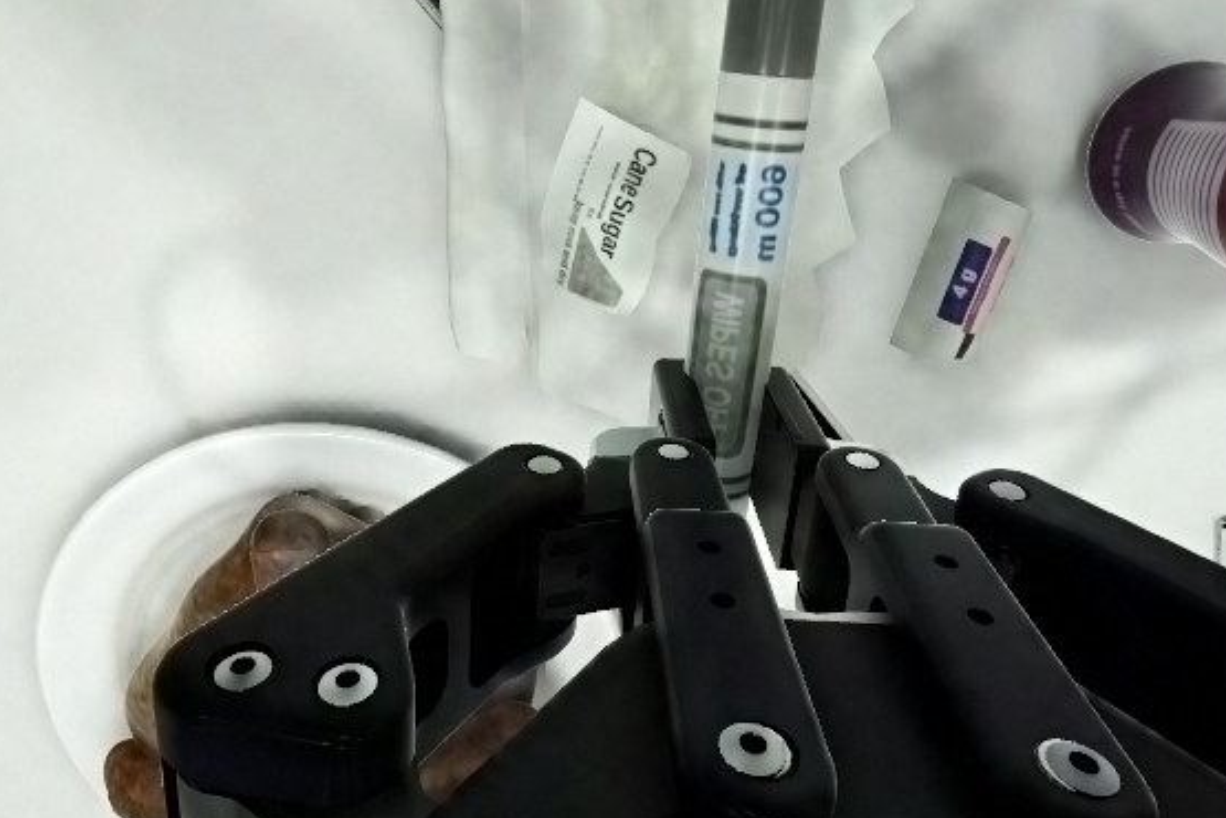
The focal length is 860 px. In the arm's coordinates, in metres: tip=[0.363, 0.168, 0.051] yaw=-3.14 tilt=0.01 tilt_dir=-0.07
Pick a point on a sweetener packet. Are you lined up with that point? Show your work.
Sweetener packet: at (615, 222)
Spot straight below the gripper: (677, 291)
Offset right in the image ≈ -0.020 m
Offset up in the image ≈ 0.019 m
Image right, in the arm's axes = (cos(yaw), sin(yaw)) = (cos(-3.14), sin(-3.14)) = (-1.000, -0.002)
Image up, in the arm's axes = (-sin(yaw), cos(yaw)) = (0.002, -1.000)
Move = offset right · image right + offset up · image up = -0.020 · (-1.000, -0.002) + 0.019 · (0.002, -1.000) = (0.020, -0.019) m
Target = tip + move = (0.363, 0.168) + (0.020, -0.019) = (0.383, 0.149) m
Length of the move = √(0.020² + (-0.019)²) = 0.028 m
Lined up (within 0.02 m)? 0.028 ≥ 0.02, so no
